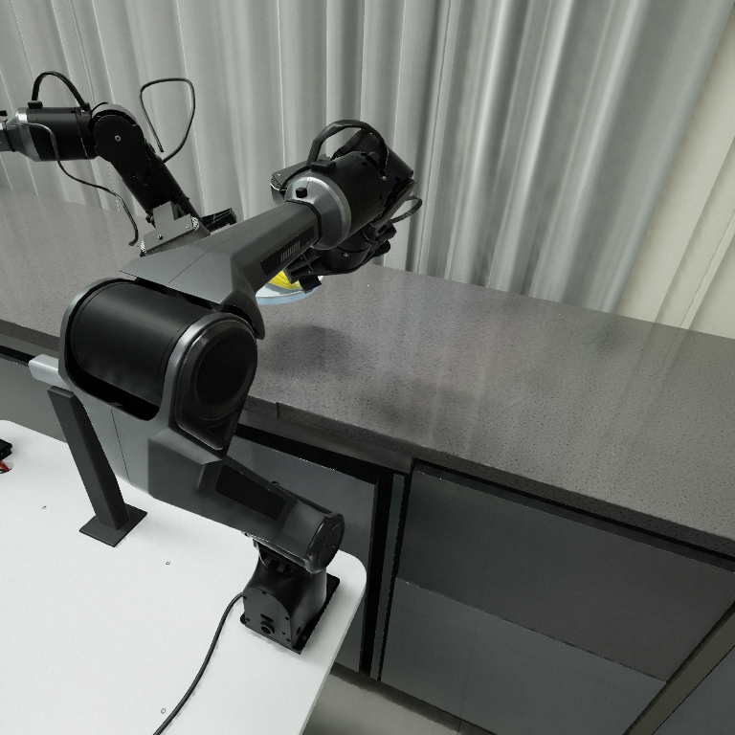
How far is the spot at pixel <60, 580> from where the picture was taken? A rough figure will do. Say it as you would aloud. Fifty-eight centimetres.
How far is the dark grey furniture at pixel <658, 621> from where the picture was taken? A rough figure will do. Say it as you would aloud. Sixty-eight centimetres.
How far is the spot at pixel <451, 400> from where the picture was taken? A rough figure will do. Say it as you would aloud. Seventy-four centimetres.
How far is the spot at pixel <63, 587> from where the picture was taken? A rough figure will do. Say it as you would aloud. Fifty-seven centimetres.
How far is the spot at pixel <405, 103> from where the picture was taken? A rough figure will do. Say it as you would aloud. Ninety-eight centimetres.
How far is the spot at pixel <728, 702> from where the picture was taken? A rough figure will do. Say it as you would aloud. Seventy-one centimetres.
Find the distance between the spot at pixel <350, 683> and the camera. A rough figure will do. Say it as you would aloud. One hundred seventeen centimetres.
